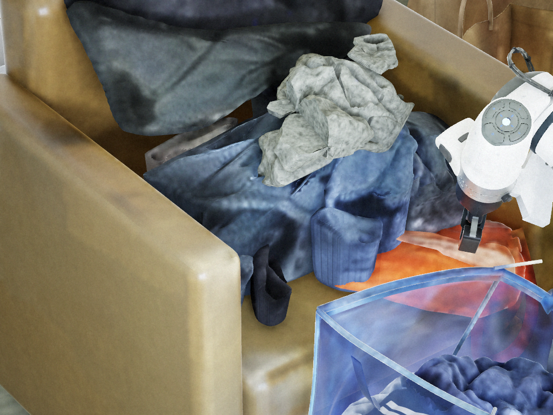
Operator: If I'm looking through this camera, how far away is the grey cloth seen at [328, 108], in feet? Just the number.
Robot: 9.8
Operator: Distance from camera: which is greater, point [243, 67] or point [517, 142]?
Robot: point [243, 67]
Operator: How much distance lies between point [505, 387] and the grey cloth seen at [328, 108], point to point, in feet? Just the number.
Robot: 1.6
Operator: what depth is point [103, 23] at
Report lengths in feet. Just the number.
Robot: 10.4
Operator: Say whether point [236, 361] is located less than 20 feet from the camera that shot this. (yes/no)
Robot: yes
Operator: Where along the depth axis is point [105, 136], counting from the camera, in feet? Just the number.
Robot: 11.1
